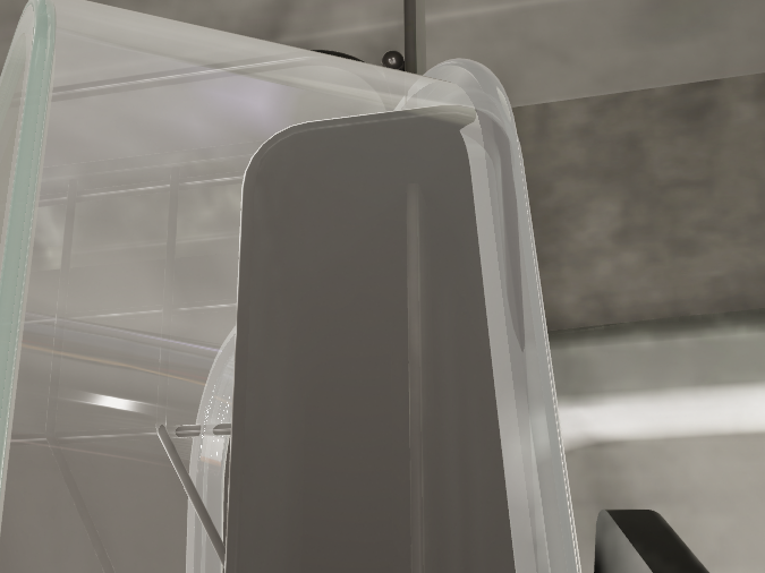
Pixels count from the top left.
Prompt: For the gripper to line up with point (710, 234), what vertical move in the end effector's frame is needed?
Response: 1 cm up

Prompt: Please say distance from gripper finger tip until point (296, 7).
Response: Approximately 17 cm

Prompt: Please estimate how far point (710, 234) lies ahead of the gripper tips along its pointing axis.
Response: Approximately 16 cm

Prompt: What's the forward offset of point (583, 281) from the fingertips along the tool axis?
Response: Approximately 16 cm

